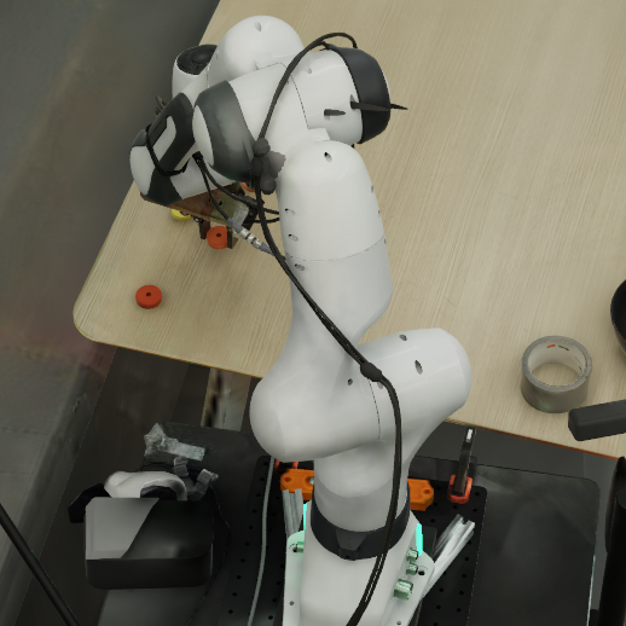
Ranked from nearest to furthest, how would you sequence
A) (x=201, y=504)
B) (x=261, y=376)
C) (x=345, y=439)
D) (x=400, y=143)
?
(x=345, y=439) < (x=201, y=504) < (x=261, y=376) < (x=400, y=143)

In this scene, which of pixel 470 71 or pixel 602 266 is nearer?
pixel 602 266

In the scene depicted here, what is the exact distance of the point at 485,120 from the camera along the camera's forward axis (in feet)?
10.165

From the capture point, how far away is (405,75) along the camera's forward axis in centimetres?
316.2

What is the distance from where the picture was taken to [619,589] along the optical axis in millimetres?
2511

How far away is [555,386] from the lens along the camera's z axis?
2.720 m

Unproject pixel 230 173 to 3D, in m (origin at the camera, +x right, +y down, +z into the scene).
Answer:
(-0.089, -0.150, 2.238)

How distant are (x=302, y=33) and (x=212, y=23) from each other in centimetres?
14.3

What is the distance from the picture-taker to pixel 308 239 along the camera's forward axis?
7.227 feet

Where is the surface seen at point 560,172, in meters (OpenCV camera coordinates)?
(0.359, -0.205, 3.028)

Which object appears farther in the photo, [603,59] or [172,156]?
[603,59]

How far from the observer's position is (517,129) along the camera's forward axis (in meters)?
3.084

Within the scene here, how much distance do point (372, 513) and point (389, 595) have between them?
121mm

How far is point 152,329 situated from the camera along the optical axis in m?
2.859

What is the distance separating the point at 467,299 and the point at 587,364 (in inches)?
8.70

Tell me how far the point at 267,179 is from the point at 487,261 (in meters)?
0.772

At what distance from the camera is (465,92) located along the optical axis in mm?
3136
